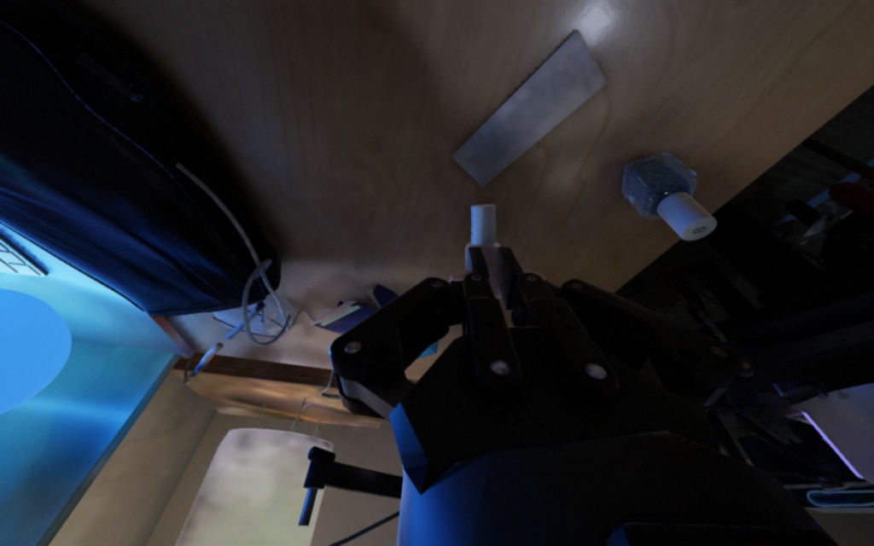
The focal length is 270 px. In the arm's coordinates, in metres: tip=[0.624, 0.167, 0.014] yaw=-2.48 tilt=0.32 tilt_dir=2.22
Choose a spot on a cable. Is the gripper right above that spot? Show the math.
Cable: pixel (247, 291)
Spot straight below the gripper: (483, 231)
Error right in the picture ≈ -0.184 m
Error up in the picture ≈ -0.048 m
Picture right, in the arm's axes = (cos(yaw), sin(yaw)) = (cos(-2.48), sin(-2.48)) = (-0.789, -0.614)
Picture up, in the arm's axes = (-sin(yaw), cos(yaw)) = (0.614, -0.789)
Move = error right × picture right + error up × picture up = -0.184 × (-0.789, -0.614) + (-0.048) × (0.614, -0.789) = (0.116, 0.151) m
Goal = tip + move = (0.624, 0.167) + (0.116, 0.151) = (0.740, 0.318) m
Length of the move = √(0.116² + 0.151²) = 0.190 m
Lined up (within 0.02 m)? 0.190 ≥ 0.02, so no
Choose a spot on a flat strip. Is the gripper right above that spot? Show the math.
Flat strip: pixel (562, 80)
Spot straight below the gripper: (483, 231)
Error right in the picture ≈ 0.040 m
Error up in the picture ≈ 0.079 m
Picture right, in the arm's axes = (cos(yaw), sin(yaw)) = (cos(-2.48), sin(-2.48)) = (-0.789, -0.614)
Picture up, in the arm's axes = (-sin(yaw), cos(yaw)) = (0.614, -0.789)
Move = error right × picture right + error up × picture up = 0.040 × (-0.789, -0.614) + 0.079 × (0.614, -0.789) = (0.017, -0.087) m
Goal = tip + move = (0.624, 0.167) + (0.017, -0.087) = (0.641, 0.080) m
Length of the move = √(0.017² + (-0.087)²) = 0.089 m
Lined up (within 0.02 m)? 0.089 ≥ 0.02, so no
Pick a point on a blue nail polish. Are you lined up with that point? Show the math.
Blue nail polish: pixel (653, 173)
Spot straight below the gripper: (483, 231)
Error right in the picture ≈ 0.112 m
Error up in the picture ≈ 0.031 m
Picture right, in the arm's axes = (cos(yaw), sin(yaw)) = (cos(-2.48), sin(-2.48)) = (-0.789, -0.614)
Picture up, in the arm's axes = (-sin(yaw), cos(yaw)) = (0.614, -0.789)
Move = error right × picture right + error up × picture up = 0.112 × (-0.789, -0.614) + 0.031 × (0.614, -0.789) = (-0.069, -0.093) m
Goal = tip + move = (0.624, 0.167) + (-0.069, -0.093) = (0.555, 0.074) m
Length of the move = √((-0.069)² + (-0.093)²) = 0.116 m
Lined up (within 0.02 m)? 0.116 ≥ 0.02, so no
